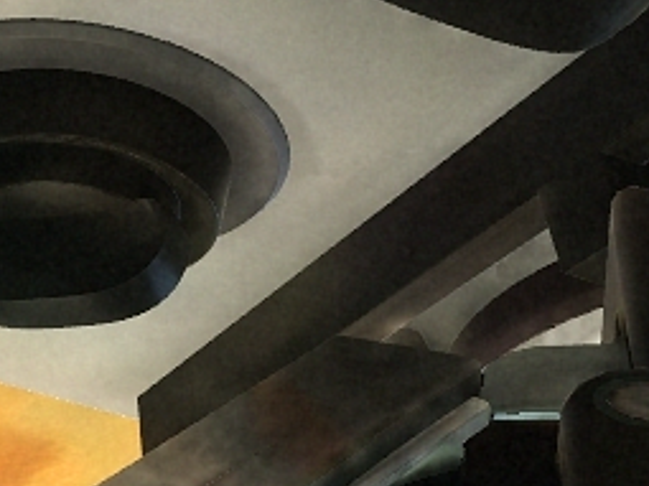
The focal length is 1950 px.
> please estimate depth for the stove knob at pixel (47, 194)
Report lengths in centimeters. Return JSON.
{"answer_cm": 20.6}
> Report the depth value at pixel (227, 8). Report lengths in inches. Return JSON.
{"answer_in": 7.7}
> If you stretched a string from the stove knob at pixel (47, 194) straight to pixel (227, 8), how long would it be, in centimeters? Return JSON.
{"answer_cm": 2.9}
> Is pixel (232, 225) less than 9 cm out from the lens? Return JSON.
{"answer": false}
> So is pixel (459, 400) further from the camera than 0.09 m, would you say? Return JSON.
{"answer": true}
